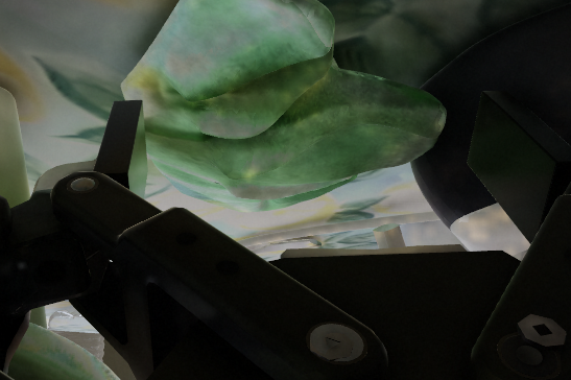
> With respect to the gripper, is the spot at pixel [7, 37] located on the left or on the right?
left
> Please tell me if, in the camera image, the end effector must shift up or down to be aimed at the green cloth @ [272, 143].
down
> How far is the green cloth @ [272, 143] in front of your fingers, counting only the direction they point (metres)?
0.007
> to point at the spot at pixel [156, 199] how must the gripper move in left right and up down
[metres] Count left and up as positive.
(+0.052, -0.103)
> Where do I need to move, side to side and up and down, to be pointing at the spot at pixel [427, 186] (metres)? Count left and up as positive.
(-0.045, -0.036)
> wrist camera vertical offset from the gripper's centerline to the spot at pixel [7, 37]
[metres] Positive means up.
+0.018
